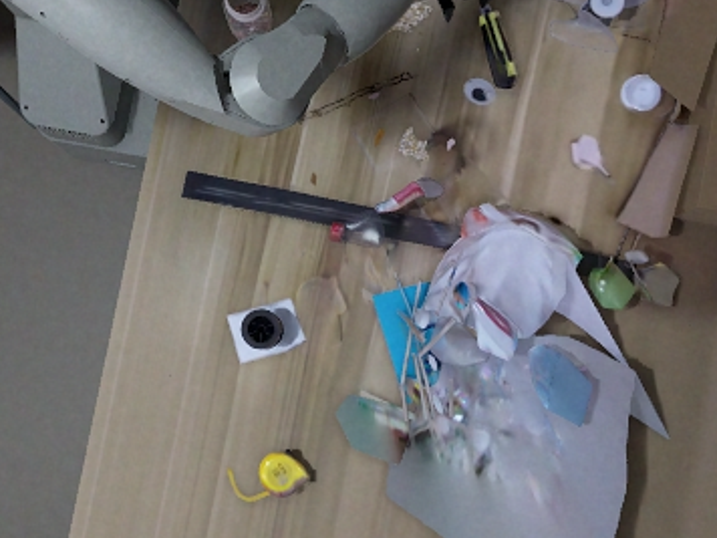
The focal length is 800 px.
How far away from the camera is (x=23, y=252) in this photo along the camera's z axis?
213.9 centimetres

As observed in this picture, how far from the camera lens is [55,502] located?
2.067 metres

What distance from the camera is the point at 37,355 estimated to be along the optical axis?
2109 millimetres

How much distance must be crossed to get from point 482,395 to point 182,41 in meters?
0.757

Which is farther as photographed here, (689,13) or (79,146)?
(79,146)

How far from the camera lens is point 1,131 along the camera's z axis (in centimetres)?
217.4

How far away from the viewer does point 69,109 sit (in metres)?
1.805

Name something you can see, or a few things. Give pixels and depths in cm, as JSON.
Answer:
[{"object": "clear plastic bottle", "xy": [369, 232], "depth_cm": 136.3}]

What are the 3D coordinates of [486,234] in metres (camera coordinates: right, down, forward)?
(0.211, -0.056, 1.337)

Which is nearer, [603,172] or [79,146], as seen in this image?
[603,172]

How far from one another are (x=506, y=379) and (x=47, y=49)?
1.218m

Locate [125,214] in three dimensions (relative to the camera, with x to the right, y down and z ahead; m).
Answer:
(-0.635, -0.148, 2.156)

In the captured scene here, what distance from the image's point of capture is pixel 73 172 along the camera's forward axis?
216.6 cm

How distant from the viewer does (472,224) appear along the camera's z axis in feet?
4.492

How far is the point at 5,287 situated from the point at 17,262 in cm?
7.3

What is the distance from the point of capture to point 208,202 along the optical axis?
1.412 metres

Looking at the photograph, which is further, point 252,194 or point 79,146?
point 79,146

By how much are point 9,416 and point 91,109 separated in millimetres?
878
